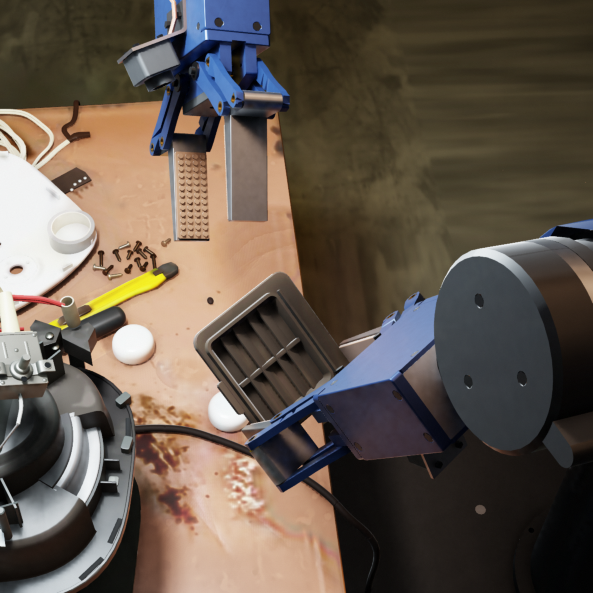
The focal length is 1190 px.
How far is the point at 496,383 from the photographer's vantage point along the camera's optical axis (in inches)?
13.86

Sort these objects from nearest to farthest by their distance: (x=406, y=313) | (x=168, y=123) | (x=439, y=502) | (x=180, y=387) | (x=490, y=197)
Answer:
(x=406, y=313) < (x=168, y=123) < (x=180, y=387) < (x=439, y=502) < (x=490, y=197)

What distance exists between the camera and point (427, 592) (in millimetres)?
1282

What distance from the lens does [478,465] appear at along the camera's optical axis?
1.385 m

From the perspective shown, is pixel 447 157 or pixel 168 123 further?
pixel 447 157

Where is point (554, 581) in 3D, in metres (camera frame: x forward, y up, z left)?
(1.221, -0.293, -0.265)

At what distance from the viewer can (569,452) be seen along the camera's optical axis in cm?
32.6

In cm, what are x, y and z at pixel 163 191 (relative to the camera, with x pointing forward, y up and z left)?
(122.5, 10.8, 13.8)

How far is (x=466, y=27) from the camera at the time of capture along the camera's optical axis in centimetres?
249.4

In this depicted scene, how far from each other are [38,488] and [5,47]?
176.3 cm

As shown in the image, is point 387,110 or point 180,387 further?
point 387,110

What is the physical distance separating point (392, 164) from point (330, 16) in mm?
448

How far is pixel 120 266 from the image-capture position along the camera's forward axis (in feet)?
3.804

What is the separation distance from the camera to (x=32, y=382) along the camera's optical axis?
72.7 cm

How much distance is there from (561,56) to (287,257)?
1.461 m

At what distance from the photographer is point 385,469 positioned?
1.376m

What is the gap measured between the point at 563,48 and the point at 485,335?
223.3 cm
